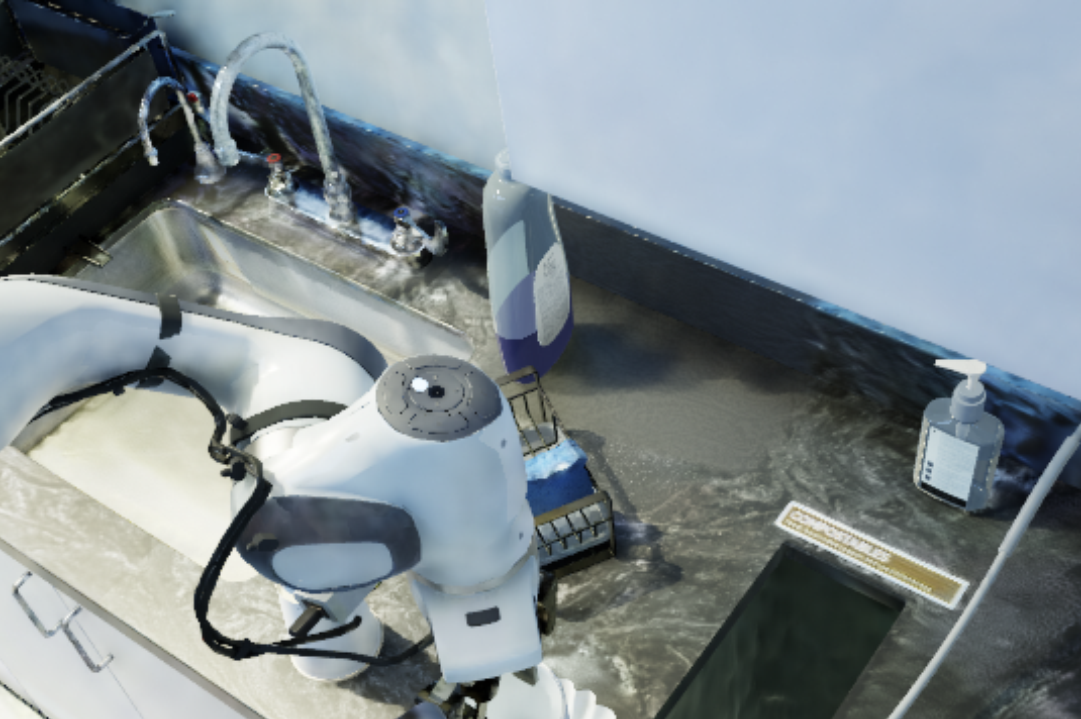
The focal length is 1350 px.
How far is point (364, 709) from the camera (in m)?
1.203
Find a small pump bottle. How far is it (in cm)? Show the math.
Location: (966, 433)
Opposite edges: (921, 426), (1002, 440)
Apparent span = √((1002 - 921)² + (440 - 426)²) = 82 px
Real span ≈ 7.1 cm
Distance = focal length × real span / apparent span = 1350 × 7.1 / 82 = 116.9 cm
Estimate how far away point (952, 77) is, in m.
0.657
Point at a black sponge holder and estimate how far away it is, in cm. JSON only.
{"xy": [609, 552], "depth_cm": 127.8}
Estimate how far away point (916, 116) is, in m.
0.685
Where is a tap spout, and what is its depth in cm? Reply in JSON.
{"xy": [247, 49], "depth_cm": 136.1}
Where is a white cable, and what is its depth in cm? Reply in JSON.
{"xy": [902, 709], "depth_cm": 109.3}
